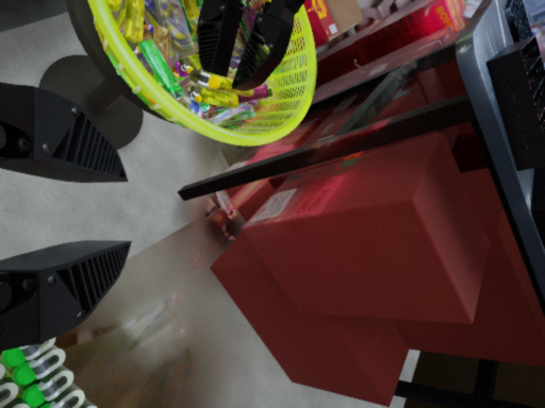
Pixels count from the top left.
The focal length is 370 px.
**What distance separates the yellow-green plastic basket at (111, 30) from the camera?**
375 millimeters.

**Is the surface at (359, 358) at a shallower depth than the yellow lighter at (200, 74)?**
No.

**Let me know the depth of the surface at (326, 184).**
636 millimeters.

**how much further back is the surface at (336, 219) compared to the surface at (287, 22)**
242 millimeters.

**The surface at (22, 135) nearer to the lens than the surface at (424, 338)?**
Yes.

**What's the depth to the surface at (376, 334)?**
914 millimeters.

